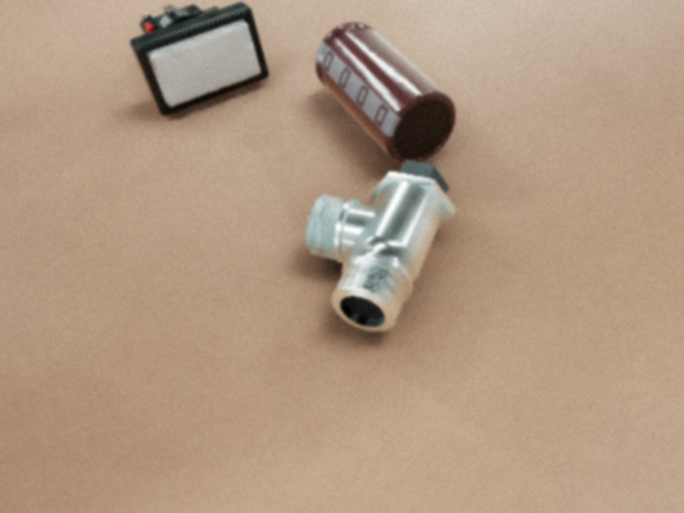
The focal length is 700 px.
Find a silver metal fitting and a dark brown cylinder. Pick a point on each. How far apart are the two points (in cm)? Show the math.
Silver metal fitting: at (381, 243), depth ≈ 21.4 cm
Dark brown cylinder: at (361, 84), depth ≈ 26.3 cm
Offset across the image ≈ 6.1 cm
Depth offset = 26.3 - 21.4 = 4.9 cm
Distance = √(offset across the image² + depth offset²) = √(6.1² + 4.9²) = 7.8 cm
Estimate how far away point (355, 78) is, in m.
0.266
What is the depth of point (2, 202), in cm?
27.0
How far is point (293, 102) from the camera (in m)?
0.303
